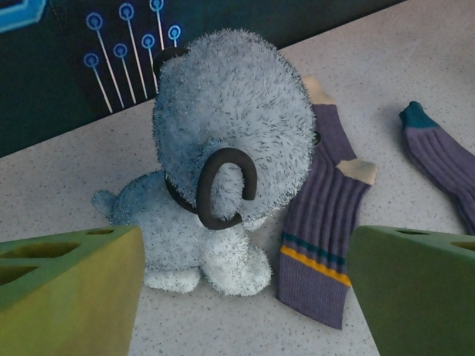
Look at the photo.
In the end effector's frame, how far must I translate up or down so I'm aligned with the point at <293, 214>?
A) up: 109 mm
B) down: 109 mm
B) down: 109 mm
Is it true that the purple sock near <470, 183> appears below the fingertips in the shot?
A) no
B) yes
A) no
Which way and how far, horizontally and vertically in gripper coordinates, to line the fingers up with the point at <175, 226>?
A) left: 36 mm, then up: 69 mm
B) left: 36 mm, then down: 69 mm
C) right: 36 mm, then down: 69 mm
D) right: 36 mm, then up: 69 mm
B) left: 36 mm, then down: 69 mm
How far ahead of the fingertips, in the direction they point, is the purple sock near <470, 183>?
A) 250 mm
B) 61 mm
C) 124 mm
A) 250 mm
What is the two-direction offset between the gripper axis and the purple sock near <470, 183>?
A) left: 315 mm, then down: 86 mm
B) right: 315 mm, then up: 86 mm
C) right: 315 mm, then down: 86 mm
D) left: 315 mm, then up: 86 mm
C) right: 315 mm, then down: 86 mm
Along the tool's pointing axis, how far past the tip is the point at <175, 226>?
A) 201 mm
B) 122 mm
B) 122 mm
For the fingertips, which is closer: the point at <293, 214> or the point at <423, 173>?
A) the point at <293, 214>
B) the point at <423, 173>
A) the point at <293, 214>
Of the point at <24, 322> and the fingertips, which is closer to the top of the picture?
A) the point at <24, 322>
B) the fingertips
B) the fingertips
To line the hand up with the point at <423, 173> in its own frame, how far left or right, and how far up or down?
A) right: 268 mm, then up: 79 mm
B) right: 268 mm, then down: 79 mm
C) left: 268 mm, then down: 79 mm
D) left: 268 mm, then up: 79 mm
B) right: 268 mm, then down: 79 mm
